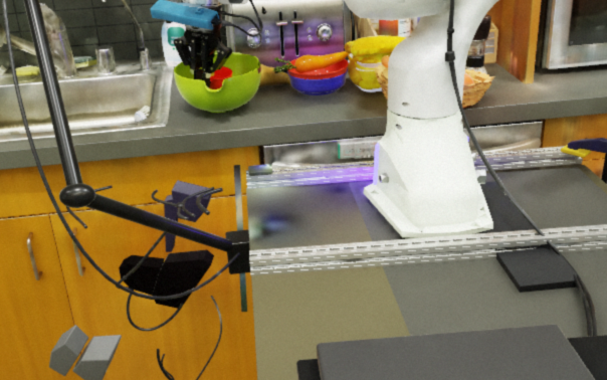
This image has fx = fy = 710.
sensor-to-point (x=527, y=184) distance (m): 1.17
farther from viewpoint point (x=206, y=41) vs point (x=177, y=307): point (x=206, y=41)
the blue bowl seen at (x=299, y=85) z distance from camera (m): 1.58
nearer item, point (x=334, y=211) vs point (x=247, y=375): point (x=334, y=211)
